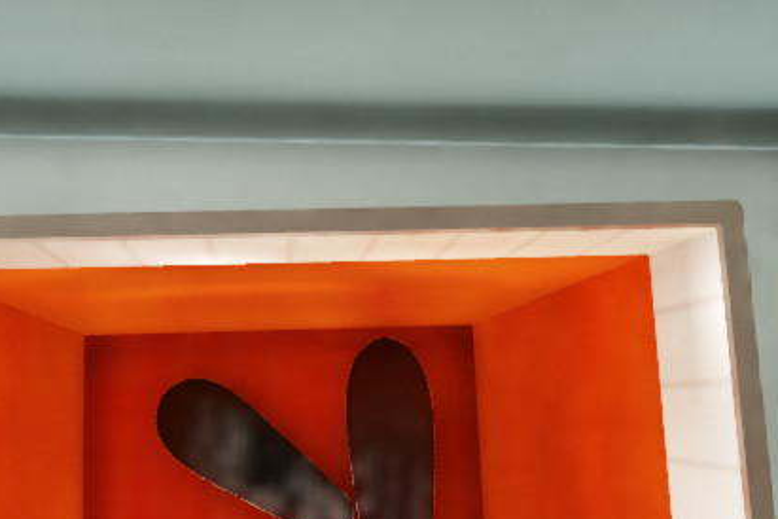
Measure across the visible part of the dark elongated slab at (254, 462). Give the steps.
Actual span ≈ 1.3 cm
Endpoints: (231, 494), (278, 431)
Apparent span = √((278 - 231)² + (494 - 431)²) = 79 px
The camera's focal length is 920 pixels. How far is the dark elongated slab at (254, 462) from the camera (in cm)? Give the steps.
Distance from the camera = focal length · actual span / apparent span = 920 · 1.3 / 79 = 15.1 cm
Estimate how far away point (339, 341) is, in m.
0.160
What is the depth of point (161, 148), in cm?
16.9
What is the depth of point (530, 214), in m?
0.073
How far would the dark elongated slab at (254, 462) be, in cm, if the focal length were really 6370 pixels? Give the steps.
Distance from the camera = focal length · actual span / apparent span = 6370 · 1.3 / 79 = 104.8 cm
